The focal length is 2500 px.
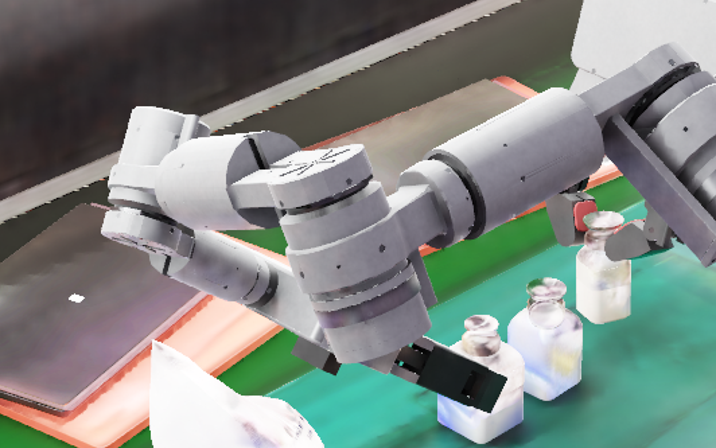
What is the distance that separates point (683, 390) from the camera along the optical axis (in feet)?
8.19

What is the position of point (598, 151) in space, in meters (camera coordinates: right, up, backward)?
(0.181, 0.055, -1.883)

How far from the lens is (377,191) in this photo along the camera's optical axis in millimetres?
1773

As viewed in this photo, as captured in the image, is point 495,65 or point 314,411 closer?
point 314,411

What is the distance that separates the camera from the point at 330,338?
1.80m

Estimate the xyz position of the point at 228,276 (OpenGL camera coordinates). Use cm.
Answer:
(-10.7, -4.3, -207.0)

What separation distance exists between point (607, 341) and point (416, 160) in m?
0.39

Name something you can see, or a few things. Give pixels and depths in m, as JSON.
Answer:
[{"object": "white bottle", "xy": [606, 281], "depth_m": 2.507}, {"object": "white bag", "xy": [256, 444], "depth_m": 2.110}]

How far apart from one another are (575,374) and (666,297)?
0.669 feet

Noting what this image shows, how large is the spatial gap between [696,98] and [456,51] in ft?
4.25

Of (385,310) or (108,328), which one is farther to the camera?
(108,328)

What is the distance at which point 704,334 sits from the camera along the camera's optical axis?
2.59 m

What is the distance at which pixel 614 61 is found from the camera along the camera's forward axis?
96.68 inches

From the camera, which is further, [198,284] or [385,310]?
[198,284]

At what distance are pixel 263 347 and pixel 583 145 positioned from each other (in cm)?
78.1

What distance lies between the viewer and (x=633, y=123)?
6.329ft

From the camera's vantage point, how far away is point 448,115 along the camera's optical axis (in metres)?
2.96

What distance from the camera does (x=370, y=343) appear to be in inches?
69.88
